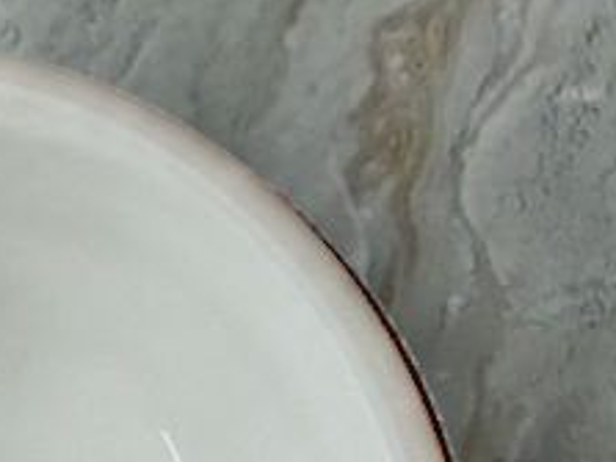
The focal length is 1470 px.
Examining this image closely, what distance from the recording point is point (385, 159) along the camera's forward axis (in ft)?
0.697

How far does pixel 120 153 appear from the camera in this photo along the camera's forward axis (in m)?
0.151

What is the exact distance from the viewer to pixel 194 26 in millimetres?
220

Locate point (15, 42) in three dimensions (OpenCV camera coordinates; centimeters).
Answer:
(-4.4, -2.9, 22.7)

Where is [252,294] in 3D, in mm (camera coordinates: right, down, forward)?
(-6, 7, 160)

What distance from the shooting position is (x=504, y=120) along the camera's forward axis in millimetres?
208

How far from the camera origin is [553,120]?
0.206 m

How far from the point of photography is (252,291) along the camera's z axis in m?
0.159

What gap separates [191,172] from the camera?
144 mm

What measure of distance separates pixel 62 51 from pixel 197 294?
2.65 inches

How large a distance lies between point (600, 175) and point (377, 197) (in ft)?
0.105

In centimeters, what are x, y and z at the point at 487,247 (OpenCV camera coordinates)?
(2.6, 0.2, 20.8)

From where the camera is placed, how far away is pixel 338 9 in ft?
0.704

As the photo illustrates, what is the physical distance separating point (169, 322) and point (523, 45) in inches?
2.62

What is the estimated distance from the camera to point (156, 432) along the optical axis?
18.8cm
